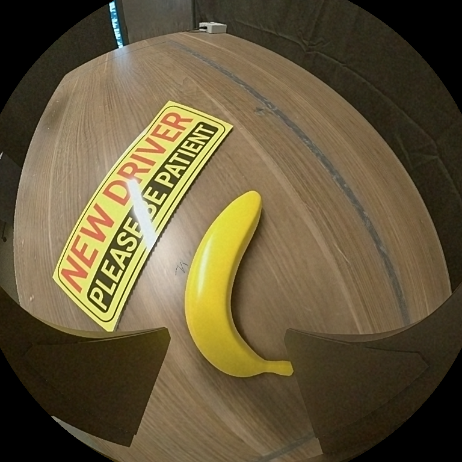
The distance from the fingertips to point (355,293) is 15.2 centimeters.
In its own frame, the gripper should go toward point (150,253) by 7.1 centimeters left and 2.6 centimeters up.
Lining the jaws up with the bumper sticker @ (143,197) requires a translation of 8.4 centimeters left and 7.4 centimeters up.
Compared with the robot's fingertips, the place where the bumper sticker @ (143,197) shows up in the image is higher.
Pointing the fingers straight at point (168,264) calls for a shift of 5.2 centimeters left and 1.8 centimeters up.
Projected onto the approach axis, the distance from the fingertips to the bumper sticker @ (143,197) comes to 9.1 centimeters.
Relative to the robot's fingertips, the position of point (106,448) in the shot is lower.
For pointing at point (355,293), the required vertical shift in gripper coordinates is down.
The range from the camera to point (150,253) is 14.9 centimeters.
